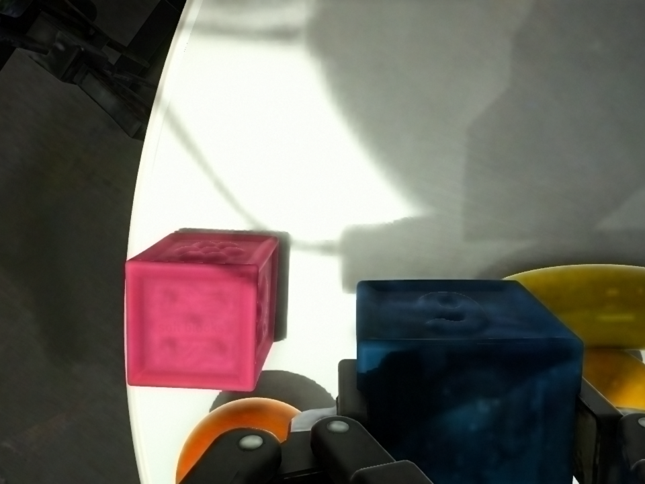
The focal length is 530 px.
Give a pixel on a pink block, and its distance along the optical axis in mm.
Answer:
(221, 278), 217 mm

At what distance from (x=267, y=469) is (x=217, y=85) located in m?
0.20

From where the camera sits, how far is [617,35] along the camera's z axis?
0.25 meters

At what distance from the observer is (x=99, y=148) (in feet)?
4.35

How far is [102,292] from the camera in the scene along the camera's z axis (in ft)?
4.56

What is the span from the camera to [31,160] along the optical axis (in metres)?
1.34

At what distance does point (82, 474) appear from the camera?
1.48 metres

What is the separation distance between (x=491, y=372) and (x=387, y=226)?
138 millimetres

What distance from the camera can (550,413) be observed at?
0.14m

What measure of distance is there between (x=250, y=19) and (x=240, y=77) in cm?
2.7

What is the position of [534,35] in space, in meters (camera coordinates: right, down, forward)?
(0.099, -0.096, 0.247)

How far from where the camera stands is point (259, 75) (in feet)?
0.83

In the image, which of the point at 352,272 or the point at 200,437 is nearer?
the point at 200,437

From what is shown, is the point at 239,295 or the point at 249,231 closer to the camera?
the point at 239,295

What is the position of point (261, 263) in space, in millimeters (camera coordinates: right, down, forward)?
(-26, 9, 223)

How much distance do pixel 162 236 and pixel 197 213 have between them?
0.84 inches

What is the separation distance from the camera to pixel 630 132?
0.831ft

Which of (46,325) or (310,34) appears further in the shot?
(46,325)
